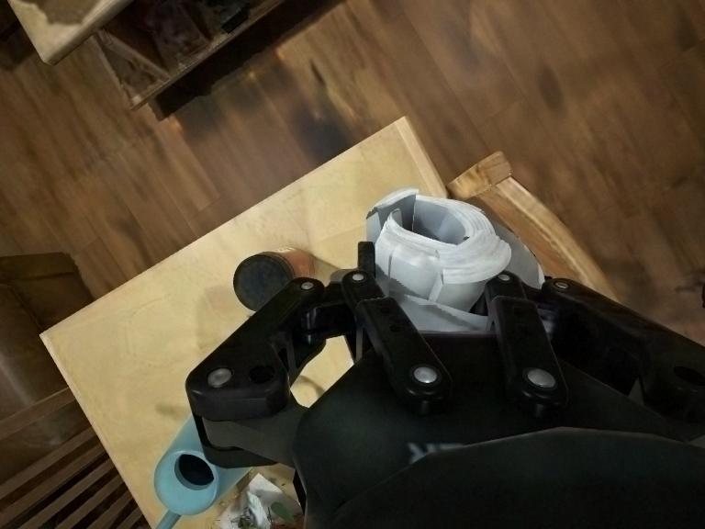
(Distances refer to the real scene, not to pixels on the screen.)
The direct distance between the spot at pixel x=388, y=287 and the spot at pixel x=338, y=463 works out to 3 in.
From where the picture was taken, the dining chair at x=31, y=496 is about 27 in away.
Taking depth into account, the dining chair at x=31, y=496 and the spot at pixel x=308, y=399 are 25 in apart.
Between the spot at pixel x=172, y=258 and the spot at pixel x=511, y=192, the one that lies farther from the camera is the spot at pixel x=172, y=258.
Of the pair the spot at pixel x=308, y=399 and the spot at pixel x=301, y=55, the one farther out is the spot at pixel x=301, y=55.
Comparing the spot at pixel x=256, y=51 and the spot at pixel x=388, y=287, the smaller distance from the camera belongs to the spot at pixel x=388, y=287.
